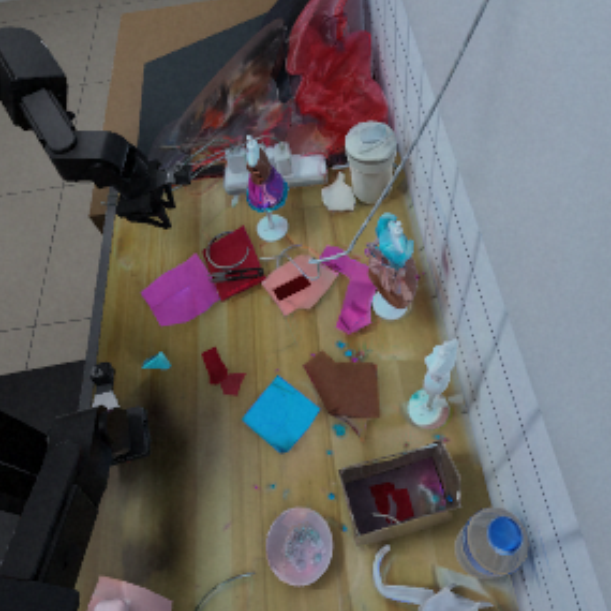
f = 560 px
Is the bright blue sheet seen at <288, 425> nearer to the point the photo was taken from than pixel <534, 344>?
1) No 2) Yes
Answer:
1)
So how far is the bright blue sheet seen at <288, 425> from the clear plastic bottle seen at <466, 547>?
1) 8 cm 2) 33 cm 3) 4 cm 4) 16 cm
Answer:
2)
How much distance separates the camera from the brown paper sheet seen at <350, 401>?
1) 95 cm 2) 50 cm
Answer:
1)
